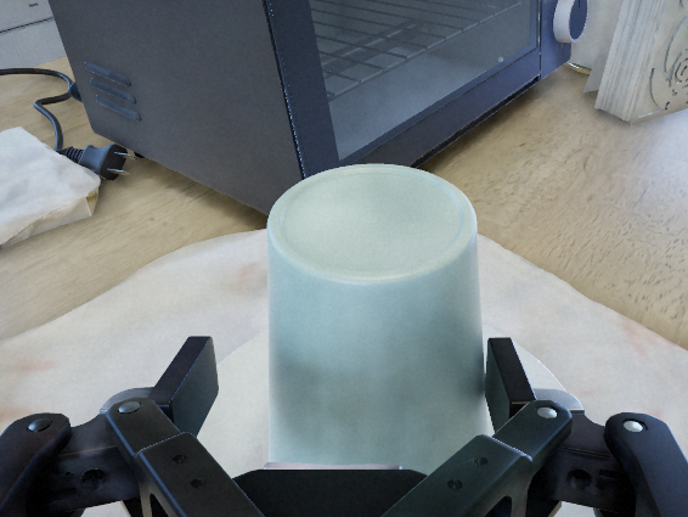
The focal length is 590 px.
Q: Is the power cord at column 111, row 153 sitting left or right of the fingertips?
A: Left.
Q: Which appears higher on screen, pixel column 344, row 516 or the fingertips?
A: In the 2D image, the fingertips appear higher than pixel column 344, row 516.
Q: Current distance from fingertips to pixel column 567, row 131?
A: I estimate 36.1 cm.
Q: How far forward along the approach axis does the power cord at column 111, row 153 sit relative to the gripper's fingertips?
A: Estimated 25.0 cm.
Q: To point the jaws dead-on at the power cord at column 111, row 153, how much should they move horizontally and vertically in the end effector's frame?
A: The gripper should go 19.0 cm left and 2.1 cm up.
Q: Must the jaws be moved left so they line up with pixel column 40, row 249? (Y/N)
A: Y.
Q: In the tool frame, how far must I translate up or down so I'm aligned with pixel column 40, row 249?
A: For the arm to point straight at pixel column 40, row 249, its up/down shift in the gripper's own frame is 2.5 cm down.
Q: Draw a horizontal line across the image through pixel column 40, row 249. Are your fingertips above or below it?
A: In the image, the fingertips are below pixel column 40, row 249.
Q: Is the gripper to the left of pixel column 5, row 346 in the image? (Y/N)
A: N.
